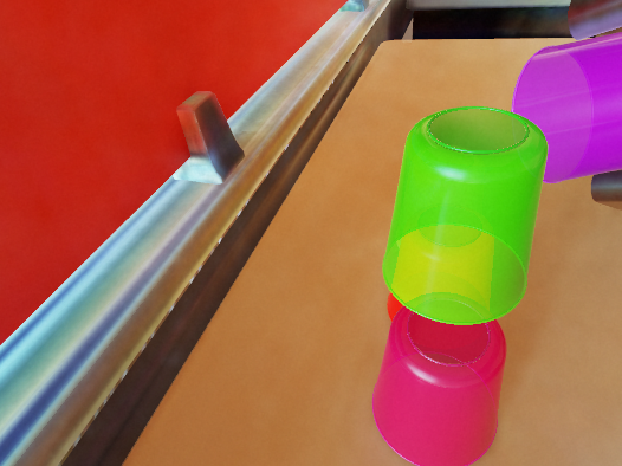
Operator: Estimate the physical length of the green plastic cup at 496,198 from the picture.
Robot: roughly 4 inches
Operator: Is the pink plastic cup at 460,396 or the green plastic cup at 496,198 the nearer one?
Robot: the green plastic cup
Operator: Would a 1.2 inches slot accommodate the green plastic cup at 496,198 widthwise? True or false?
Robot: false
